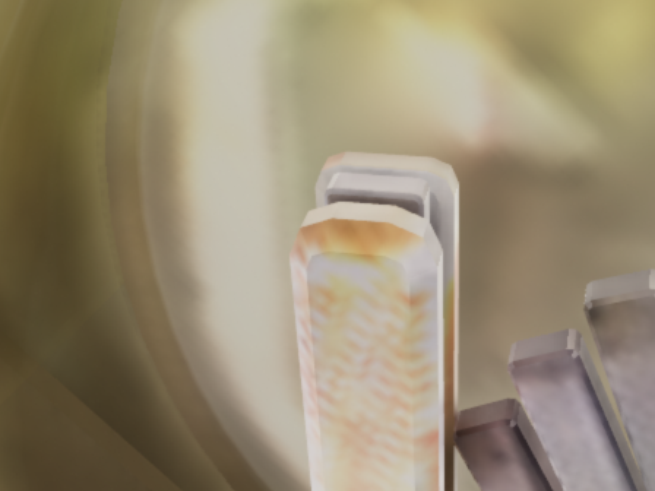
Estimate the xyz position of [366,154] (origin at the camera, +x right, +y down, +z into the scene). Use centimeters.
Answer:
(0.5, -1.0, 13.3)

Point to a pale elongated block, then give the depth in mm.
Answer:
(405, 311), 122 mm

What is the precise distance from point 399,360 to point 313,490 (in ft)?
0.086

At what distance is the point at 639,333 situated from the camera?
13.2cm

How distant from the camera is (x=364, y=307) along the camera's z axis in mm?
123

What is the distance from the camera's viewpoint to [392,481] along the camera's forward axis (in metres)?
0.136

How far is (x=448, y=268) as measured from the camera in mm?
134

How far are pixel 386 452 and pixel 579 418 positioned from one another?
26mm

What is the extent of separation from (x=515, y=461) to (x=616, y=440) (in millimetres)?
13

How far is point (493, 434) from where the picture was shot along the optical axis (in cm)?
14.6

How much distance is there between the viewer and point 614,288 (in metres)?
0.132

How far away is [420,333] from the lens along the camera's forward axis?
124 mm

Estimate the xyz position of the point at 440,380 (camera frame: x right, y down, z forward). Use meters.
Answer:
(0.013, 0.015, 0.131)

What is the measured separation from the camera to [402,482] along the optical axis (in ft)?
0.444
